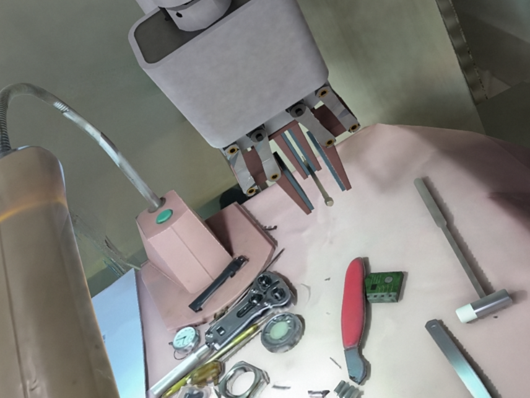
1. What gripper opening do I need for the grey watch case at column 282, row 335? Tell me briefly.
roughly 3.3 centimetres
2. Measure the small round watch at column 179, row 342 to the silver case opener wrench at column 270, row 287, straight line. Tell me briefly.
Somewhere around 9.0 centimetres.
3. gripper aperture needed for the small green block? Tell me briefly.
Roughly 2.5 centimetres.
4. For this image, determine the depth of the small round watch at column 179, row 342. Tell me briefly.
Its depth is about 53.0 centimetres.
